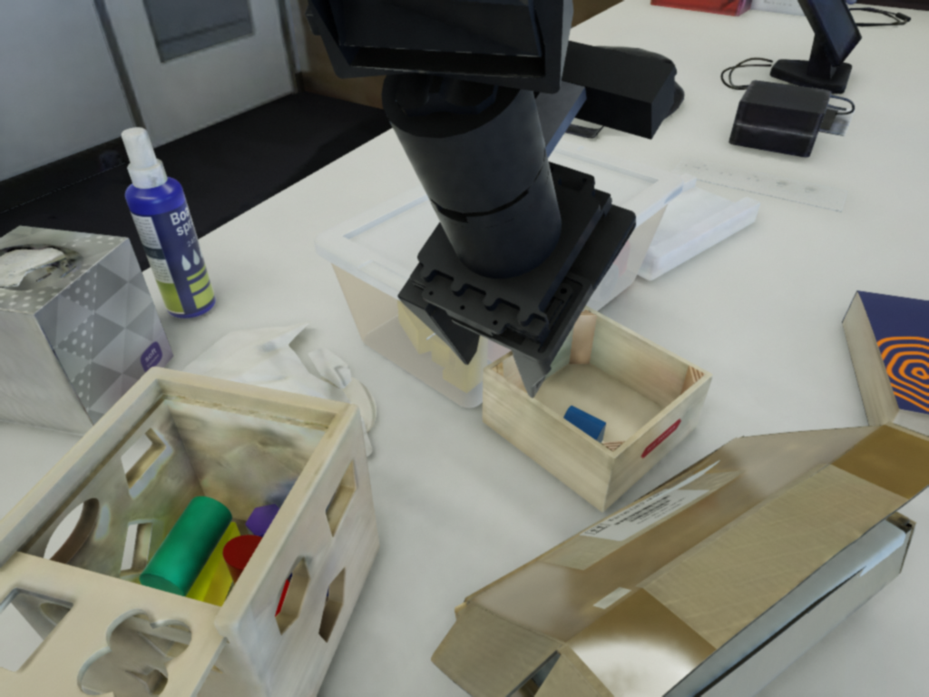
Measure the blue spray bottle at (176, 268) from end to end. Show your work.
Actual size ≈ 14.0 cm
Edges: (152, 187), (191, 317)
Size in pixels = √((191 - 152)² + (317 - 187)²) = 136 px
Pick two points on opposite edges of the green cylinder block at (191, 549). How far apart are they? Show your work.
Actual size ≈ 2.9 cm
Edges: (167, 535), (207, 559)
Size in pixels = √((207 - 167)² + (559 - 535)²) = 47 px
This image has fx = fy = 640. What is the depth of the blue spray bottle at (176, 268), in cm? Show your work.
Distance from the camera = focal length · actual size / size in pixels = 640 · 14.0 / 136 = 65.9 cm
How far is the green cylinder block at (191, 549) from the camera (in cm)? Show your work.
Distance from the camera = focal length · actual size / size in pixels = 640 · 2.9 / 47 = 39.5 cm
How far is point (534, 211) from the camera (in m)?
0.286
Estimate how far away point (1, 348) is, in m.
0.496
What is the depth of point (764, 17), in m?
1.669
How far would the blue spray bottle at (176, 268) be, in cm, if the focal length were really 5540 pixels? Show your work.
Distance from the camera = focal length · actual size / size in pixels = 5540 · 14.0 / 136 = 570.3 cm
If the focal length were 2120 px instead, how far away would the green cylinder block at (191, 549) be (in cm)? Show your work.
Distance from the camera = focal length · actual size / size in pixels = 2120 · 2.9 / 47 = 130.8 cm
